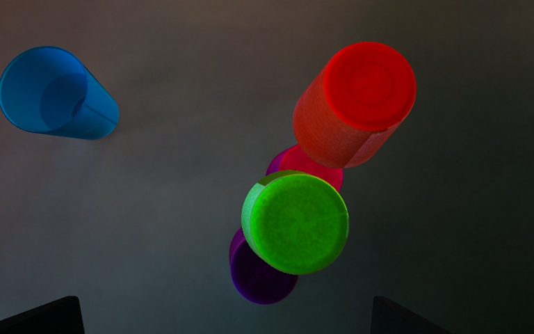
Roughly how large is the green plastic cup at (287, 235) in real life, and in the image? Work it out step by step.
Physical span: about 5.3 cm
Opposite edges: (272, 267), (317, 177)
Span in pixels = sqrt((317 - 272)^2 + (267 - 177)^2) = 101 px
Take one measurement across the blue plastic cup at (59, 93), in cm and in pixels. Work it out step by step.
Physical span: about 7.3 cm
Opposite edges: (54, 135), (65, 49)
Span in pixels = sqrt((65 - 54)^2 + (135 - 49)^2) = 87 px
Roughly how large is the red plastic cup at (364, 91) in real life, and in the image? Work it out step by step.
Physical span: about 9.7 cm
Opposite edges: (311, 159), (397, 51)
Span in pixels = sqrt((397 - 311)^2 + (159 - 51)^2) = 138 px
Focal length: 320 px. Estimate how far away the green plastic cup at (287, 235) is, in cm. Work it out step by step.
Depth = focal length * physical span / span in pixels = 320 * 5.3 / 101 = 16.8 cm
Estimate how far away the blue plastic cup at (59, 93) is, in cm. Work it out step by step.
Depth = focal length * physical span / span in pixels = 320 * 7.3 / 87 = 26.9 cm
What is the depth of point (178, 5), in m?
0.365
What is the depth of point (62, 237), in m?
0.334
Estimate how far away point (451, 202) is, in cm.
33.5
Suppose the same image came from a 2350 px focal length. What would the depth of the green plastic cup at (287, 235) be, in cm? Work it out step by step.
Depth = focal length * physical span / span in pixels = 2350 * 5.3 / 101 = 123.3 cm
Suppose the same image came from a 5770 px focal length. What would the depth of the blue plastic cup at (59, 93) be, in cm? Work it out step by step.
Depth = focal length * physical span / span in pixels = 5770 * 7.3 / 87 = 484.1 cm
